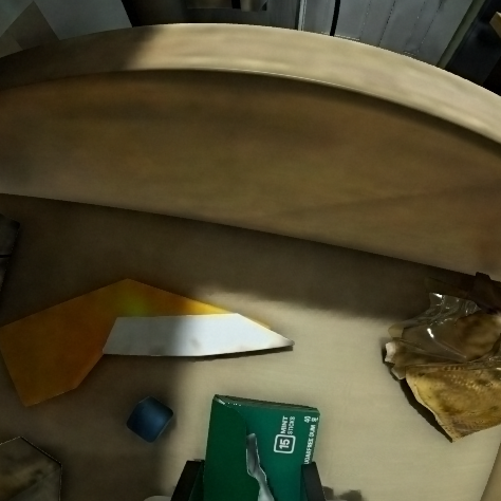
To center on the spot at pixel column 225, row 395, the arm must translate left.
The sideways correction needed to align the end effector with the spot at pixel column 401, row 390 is 77 mm to the right.
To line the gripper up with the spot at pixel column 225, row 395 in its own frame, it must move 41 mm up.
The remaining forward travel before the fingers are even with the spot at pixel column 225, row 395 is 11 mm.
